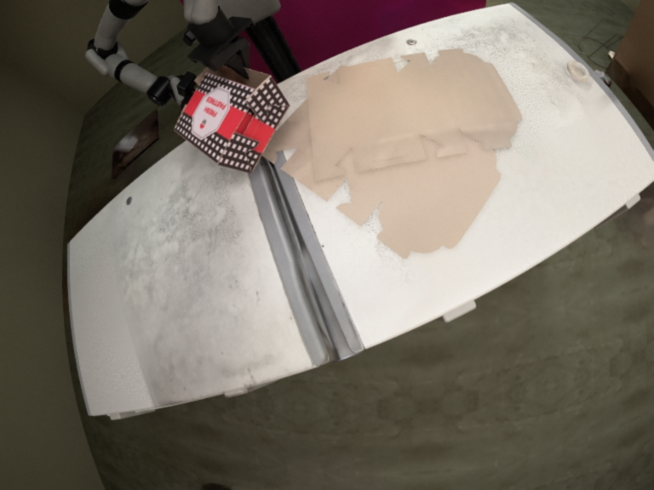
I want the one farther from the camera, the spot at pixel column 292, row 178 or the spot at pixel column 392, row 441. The spot at pixel column 392, row 441.
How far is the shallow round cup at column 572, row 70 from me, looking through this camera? 0.423 m.
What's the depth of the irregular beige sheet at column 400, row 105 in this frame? 0.533 m.
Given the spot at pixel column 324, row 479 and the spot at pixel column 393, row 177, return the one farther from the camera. The spot at pixel column 324, row 479.
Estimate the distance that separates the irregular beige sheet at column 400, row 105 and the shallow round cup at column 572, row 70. 0.456 m.
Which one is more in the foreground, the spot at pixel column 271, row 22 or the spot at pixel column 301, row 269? The spot at pixel column 301, row 269.
